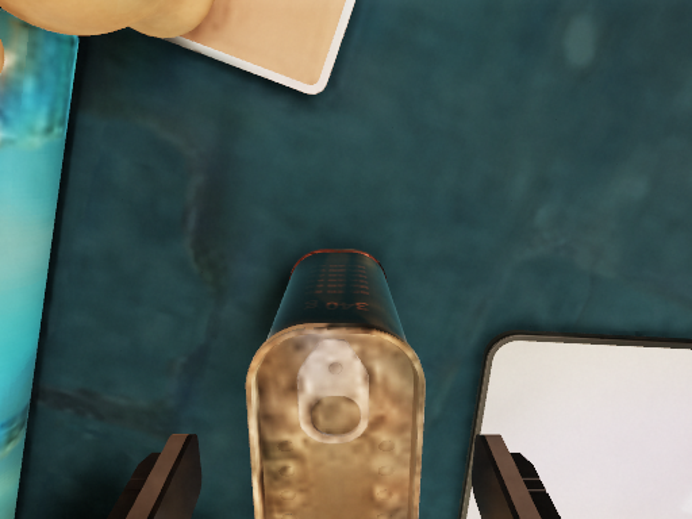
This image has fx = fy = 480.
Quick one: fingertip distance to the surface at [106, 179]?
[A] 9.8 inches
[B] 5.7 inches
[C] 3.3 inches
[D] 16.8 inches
[B] 5.7 inches
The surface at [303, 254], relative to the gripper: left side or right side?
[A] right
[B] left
[B] left
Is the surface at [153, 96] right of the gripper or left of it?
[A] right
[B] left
[B] left
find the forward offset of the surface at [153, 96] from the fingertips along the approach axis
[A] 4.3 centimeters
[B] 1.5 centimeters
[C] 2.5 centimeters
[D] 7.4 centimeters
[D] 7.4 centimeters
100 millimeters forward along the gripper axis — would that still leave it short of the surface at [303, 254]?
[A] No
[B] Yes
[A] No
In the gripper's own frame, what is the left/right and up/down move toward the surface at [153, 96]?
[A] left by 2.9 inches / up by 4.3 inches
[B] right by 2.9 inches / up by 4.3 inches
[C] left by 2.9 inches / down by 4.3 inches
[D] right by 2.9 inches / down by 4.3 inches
[A] left by 2.9 inches / up by 4.3 inches
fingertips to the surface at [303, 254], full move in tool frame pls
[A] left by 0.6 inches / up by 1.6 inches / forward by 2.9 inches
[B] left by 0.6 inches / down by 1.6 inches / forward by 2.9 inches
[A] left by 0.6 inches / up by 1.6 inches / forward by 2.9 inches
